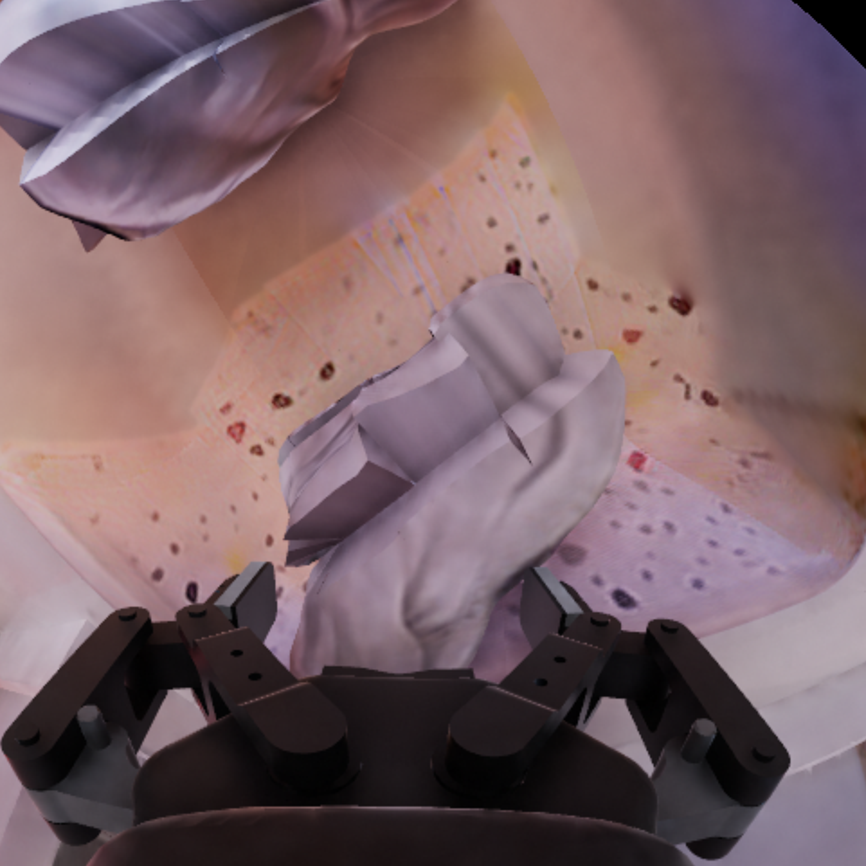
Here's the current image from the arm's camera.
Measured sideways from the fingers, the position of the surface at column 80, row 355 is 6.1 in to the left.
To touch the surface at column 341, row 323, the robot must shift its gripper 1.1 in to the left, 4.0 in up and 2.8 in forward.
The TCP must translate sideways to align with the surface at column 27, row 213, by 7.4 in to the left.
